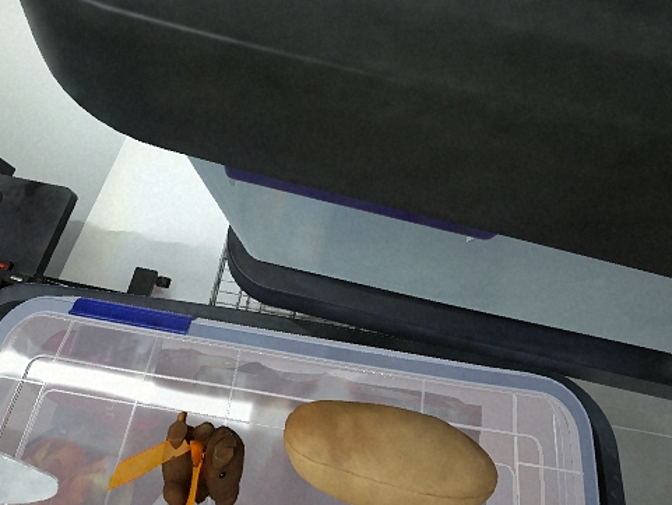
**How far into the scene is the small plush bear located at (213, 452), counting from the camera?
A. 0.53 m
B. 0.25 m
C. 2.35 m
D. 1.11 m**
B. 0.25 m

**Find the depth of the light brown oval toy located at (322, 451).
A. 0.12 m
B. 0.45 m
C. 0.24 m**
C. 0.24 m

**farther from camera: the spot at (615, 221) or the spot at (506, 344)?
A. the spot at (615, 221)
B. the spot at (506, 344)**
B. the spot at (506, 344)

**The light brown oval toy located at (322, 451) to the small plush bear located at (213, 452), how far?
A. 0.16 m
B. 0.08 m**
B. 0.08 m

**Where along the depth axis is the spot at (169, 157), counting from the camera?
A. 1.43 m
B. 0.84 m**
A. 1.43 m

